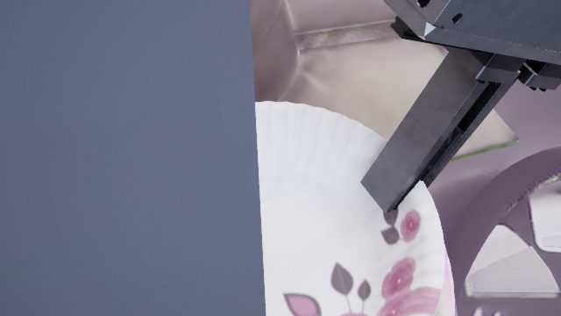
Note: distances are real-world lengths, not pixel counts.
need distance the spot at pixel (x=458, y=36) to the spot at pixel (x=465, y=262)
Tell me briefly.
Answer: The distance is about 7.0 inches.
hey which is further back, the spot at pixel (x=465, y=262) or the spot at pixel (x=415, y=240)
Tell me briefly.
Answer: I'd go with the spot at pixel (x=465, y=262).
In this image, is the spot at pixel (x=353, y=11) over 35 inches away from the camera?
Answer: Nope.
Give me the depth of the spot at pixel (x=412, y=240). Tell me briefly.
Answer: 15.0 inches from the camera.
